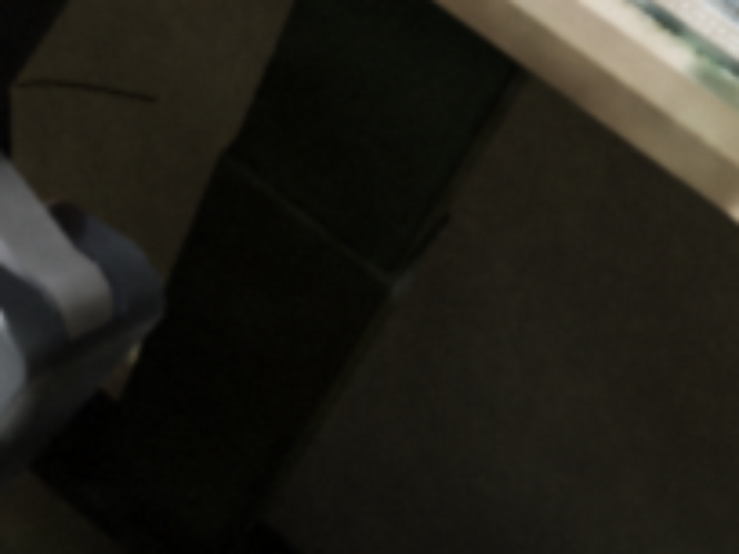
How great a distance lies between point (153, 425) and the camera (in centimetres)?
114.3

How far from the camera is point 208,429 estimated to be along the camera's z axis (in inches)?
43.57

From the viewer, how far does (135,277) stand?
8.67 inches

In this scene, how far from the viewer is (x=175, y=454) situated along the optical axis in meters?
1.15

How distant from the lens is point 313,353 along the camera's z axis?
0.99 meters

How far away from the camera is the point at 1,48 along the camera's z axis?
208 millimetres

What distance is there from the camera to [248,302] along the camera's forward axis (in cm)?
99.3

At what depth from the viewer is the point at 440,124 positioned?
2.687 ft

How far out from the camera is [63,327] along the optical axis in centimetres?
20.9
